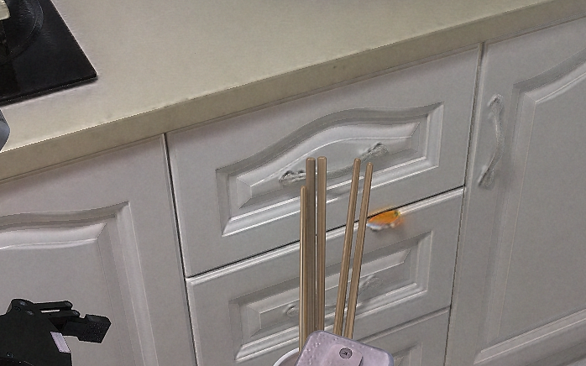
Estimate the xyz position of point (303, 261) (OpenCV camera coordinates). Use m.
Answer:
(0.007, 0.055, 0.654)

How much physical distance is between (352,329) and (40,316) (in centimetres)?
21.6

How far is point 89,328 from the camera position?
25.19 inches

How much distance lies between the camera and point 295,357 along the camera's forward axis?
2.207 ft

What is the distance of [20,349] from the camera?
1.830 ft

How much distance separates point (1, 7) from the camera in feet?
3.242

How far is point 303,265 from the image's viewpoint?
0.654m

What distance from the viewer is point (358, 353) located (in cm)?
41.4

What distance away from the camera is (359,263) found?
65.3cm

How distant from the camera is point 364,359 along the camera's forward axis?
0.415m

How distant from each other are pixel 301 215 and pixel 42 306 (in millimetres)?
189

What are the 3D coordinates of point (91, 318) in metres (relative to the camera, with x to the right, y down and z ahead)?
(-0.140, 0.095, 0.641)
